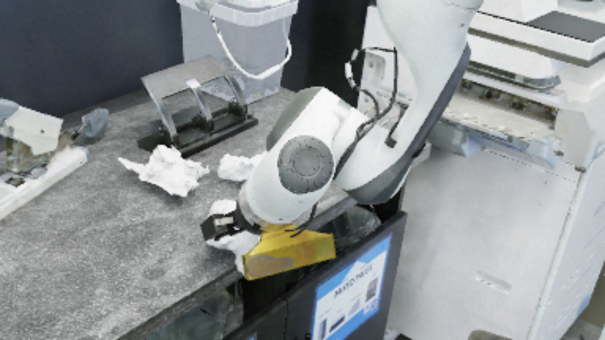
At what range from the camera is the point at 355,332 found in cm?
175.2

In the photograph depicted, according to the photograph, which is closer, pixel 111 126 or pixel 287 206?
pixel 287 206

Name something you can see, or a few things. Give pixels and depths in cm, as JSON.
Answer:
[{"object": "white crumpled paper", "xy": [177, 170], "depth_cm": 135.8}, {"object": "hole punch", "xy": [189, 133], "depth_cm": 155.4}]

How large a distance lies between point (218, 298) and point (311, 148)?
26.80 inches

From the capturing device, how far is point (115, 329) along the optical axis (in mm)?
1032

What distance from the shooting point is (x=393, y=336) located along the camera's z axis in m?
2.337

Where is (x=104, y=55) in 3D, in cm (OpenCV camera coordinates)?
(-43.0, -24.6, 166.0)

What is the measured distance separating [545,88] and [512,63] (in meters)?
0.100

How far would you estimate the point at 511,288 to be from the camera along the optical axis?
205.1 centimetres

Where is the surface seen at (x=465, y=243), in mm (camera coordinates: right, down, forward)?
(453, 205, 2096)

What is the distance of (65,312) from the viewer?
1054 millimetres

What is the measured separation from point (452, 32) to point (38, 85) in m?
0.998

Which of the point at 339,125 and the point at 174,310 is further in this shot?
the point at 174,310

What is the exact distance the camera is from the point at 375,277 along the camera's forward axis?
1.723 metres

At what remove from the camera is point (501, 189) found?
1.975 m

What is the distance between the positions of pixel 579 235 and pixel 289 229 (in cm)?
121.1

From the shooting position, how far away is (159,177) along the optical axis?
4.426 feet

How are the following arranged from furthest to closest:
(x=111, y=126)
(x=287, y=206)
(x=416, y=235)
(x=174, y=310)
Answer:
1. (x=416, y=235)
2. (x=111, y=126)
3. (x=174, y=310)
4. (x=287, y=206)
